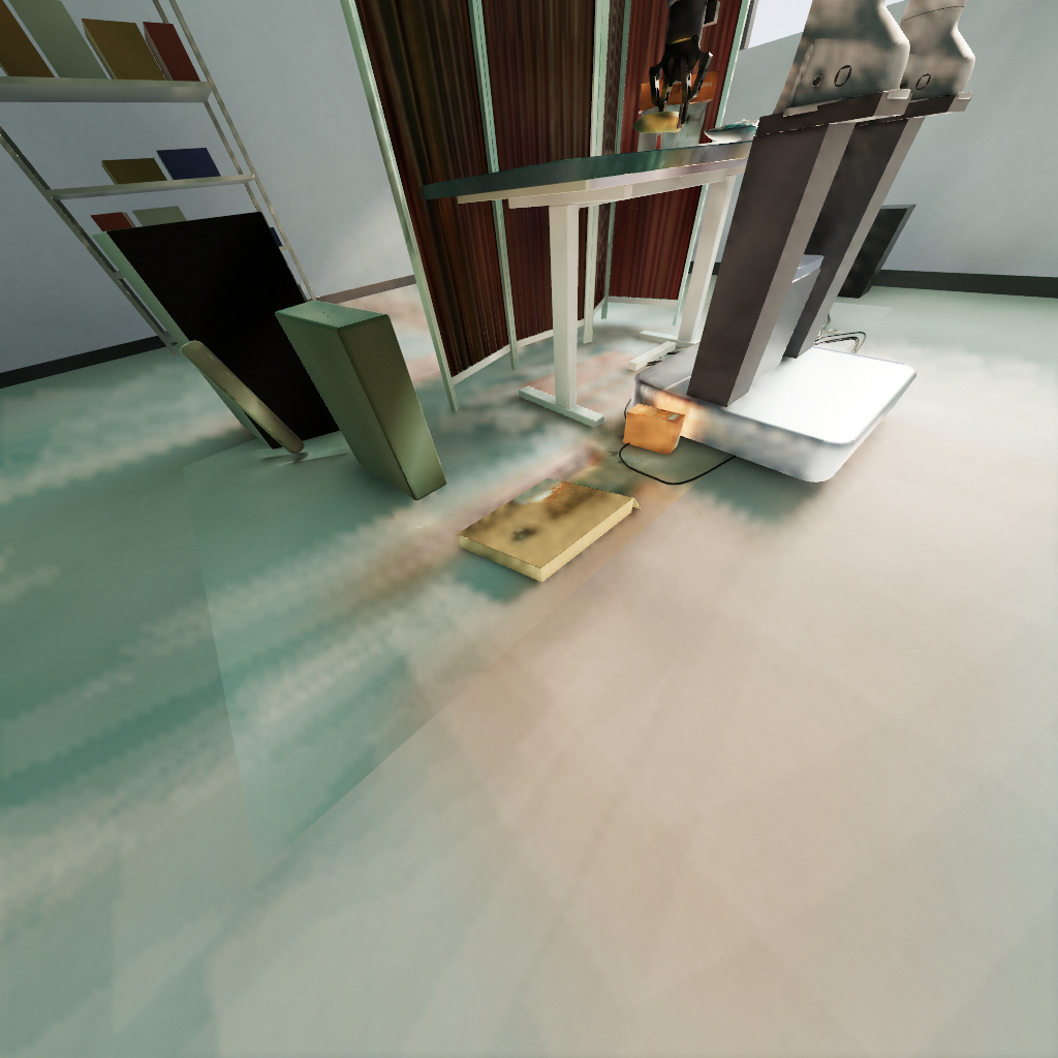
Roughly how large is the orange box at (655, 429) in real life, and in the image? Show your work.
Real size ≈ 18.7 cm
Edges: (626, 422), (679, 435)
Size in the image = √((679 - 626)² + (435 - 422)²) = 55 px
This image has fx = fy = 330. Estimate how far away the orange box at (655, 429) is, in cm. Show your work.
Distance from the camera = focal length × real size / size in the image = 330 × 18.7 / 55 = 112.2 cm
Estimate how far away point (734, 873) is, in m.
0.466
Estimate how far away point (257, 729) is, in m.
0.656
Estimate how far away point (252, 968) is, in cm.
44.7
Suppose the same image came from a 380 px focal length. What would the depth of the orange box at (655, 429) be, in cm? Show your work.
Distance from the camera = focal length × real size / size in the image = 380 × 18.7 / 55 = 129.2 cm
